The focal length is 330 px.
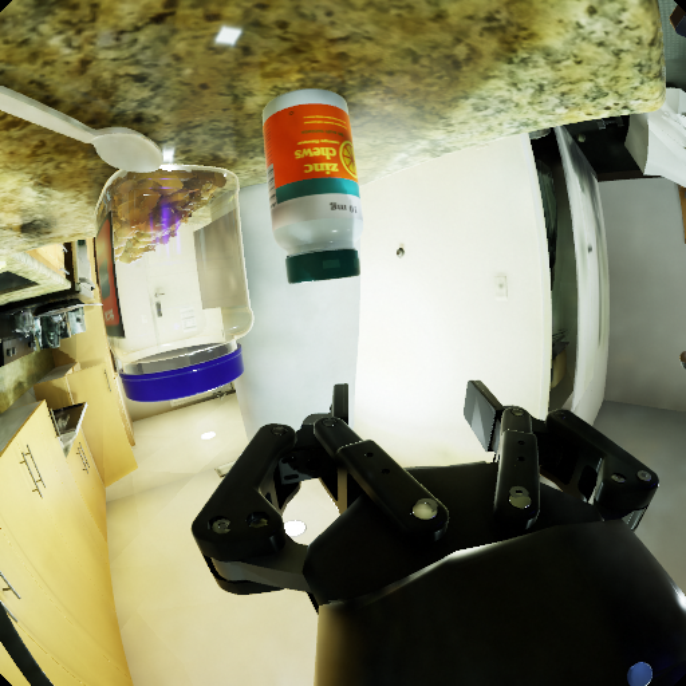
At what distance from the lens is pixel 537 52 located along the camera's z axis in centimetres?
9.3

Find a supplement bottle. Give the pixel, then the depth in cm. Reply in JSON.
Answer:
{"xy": [312, 156], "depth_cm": 14.2}

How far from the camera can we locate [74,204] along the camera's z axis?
0.655 feet

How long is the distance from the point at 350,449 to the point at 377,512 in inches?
0.89

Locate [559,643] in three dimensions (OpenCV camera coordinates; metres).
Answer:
(0.024, 0.034, 0.020)

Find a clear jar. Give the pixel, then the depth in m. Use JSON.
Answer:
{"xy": [169, 235], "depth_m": 0.193}

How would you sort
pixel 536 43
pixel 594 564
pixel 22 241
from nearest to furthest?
pixel 594 564 → pixel 536 43 → pixel 22 241

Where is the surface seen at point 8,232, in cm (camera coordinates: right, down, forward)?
(-32.3, -10.7, 18.5)

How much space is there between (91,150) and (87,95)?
0.061 metres

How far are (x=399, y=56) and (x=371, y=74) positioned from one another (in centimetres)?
2.0

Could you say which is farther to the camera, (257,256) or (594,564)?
(257,256)

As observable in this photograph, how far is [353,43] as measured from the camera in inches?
3.94

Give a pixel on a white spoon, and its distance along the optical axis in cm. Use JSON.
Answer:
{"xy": [130, 154], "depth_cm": 15.0}

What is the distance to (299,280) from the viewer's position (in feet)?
0.531

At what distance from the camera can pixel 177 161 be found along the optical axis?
19.3 centimetres

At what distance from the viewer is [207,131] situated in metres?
0.162

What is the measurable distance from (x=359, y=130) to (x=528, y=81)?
0.392 ft

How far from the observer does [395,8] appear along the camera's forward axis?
7.7 cm

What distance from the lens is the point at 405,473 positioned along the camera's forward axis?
83 millimetres

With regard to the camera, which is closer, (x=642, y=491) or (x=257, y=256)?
(x=642, y=491)
